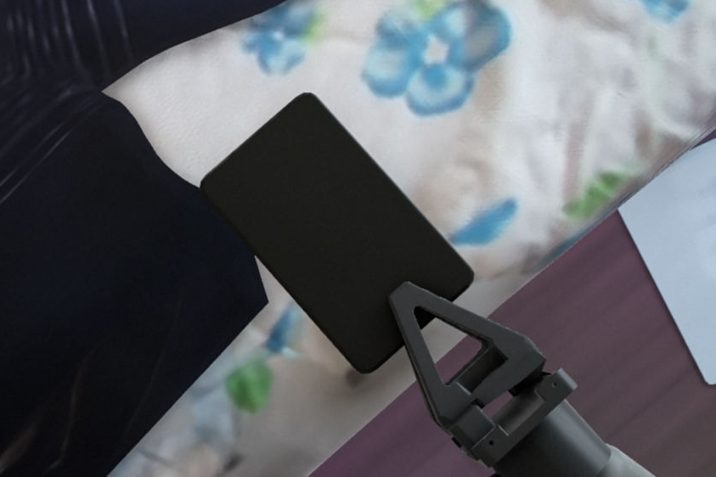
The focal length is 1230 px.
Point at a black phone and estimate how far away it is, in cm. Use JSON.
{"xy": [348, 275], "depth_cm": 70.5}
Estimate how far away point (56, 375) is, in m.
0.77
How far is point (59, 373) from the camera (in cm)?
76.9
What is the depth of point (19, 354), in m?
0.77
